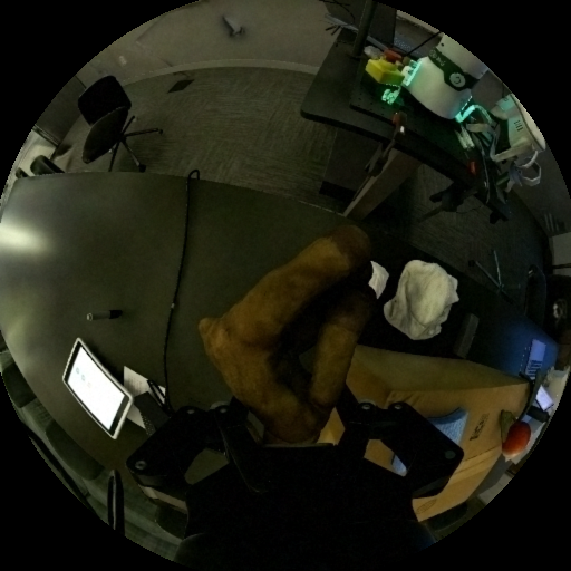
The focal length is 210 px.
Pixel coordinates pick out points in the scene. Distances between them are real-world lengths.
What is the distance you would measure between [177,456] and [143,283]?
47.8 cm

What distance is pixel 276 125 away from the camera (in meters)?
1.220

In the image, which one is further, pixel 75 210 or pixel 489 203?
pixel 75 210

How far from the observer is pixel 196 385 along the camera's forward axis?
0.419 meters

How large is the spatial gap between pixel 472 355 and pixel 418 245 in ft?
3.152

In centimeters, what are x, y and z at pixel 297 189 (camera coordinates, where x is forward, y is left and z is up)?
(119.4, -7.4, 60.6)

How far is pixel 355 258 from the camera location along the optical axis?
0.332ft

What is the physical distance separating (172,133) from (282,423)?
6.570ft

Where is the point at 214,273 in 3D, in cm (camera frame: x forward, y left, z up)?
(43.3, 15.5, 2.6)

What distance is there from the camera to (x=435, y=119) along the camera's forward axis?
28.0 cm

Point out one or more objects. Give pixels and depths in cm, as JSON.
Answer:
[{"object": "brown plush animal", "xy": [281, 328], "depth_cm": 10.5}, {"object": "white crumpled cloth", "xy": [421, 320], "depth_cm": 40.6}, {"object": "stop switch", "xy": [377, 81], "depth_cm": 24.1}, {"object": "tablet", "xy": [109, 400], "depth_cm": 35.6}]

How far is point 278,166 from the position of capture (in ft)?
3.938

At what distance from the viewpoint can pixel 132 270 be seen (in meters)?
0.430

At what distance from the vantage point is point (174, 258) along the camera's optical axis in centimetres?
43.3

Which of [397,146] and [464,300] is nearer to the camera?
[397,146]

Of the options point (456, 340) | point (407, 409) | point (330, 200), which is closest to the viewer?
point (407, 409)

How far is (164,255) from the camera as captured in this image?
0.433 m

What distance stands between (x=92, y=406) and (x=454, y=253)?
2145 millimetres
